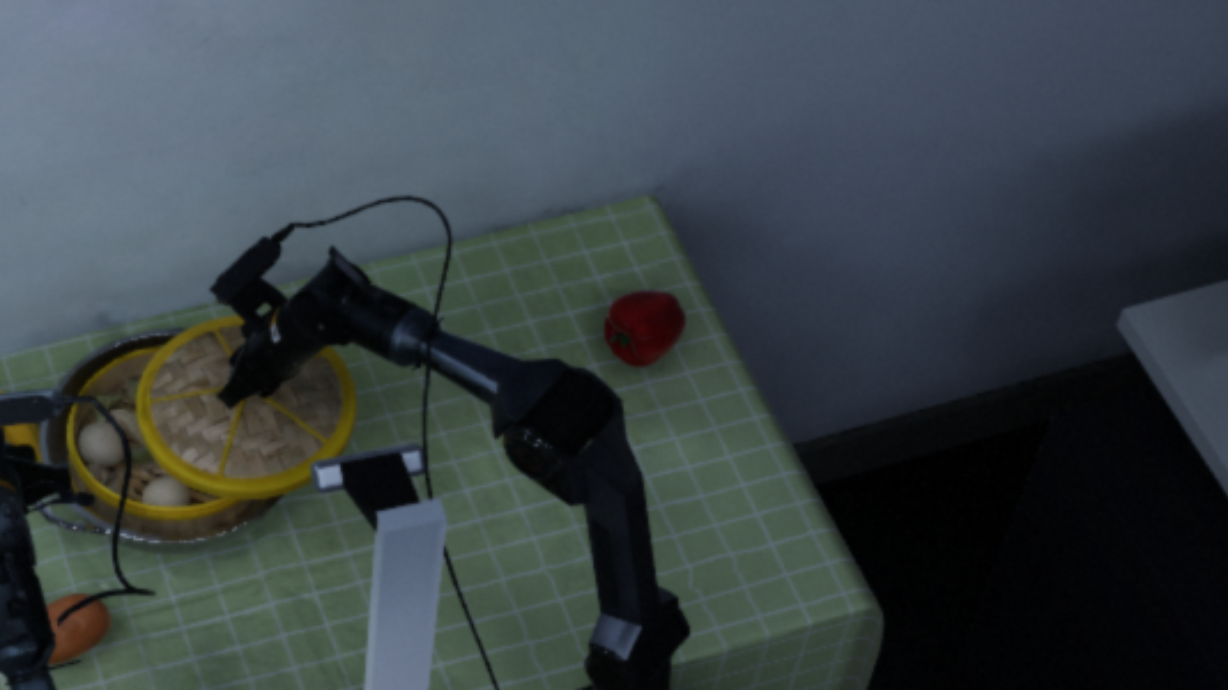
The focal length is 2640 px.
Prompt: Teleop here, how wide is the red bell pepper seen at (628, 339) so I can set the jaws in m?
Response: Around 0.09 metres across.

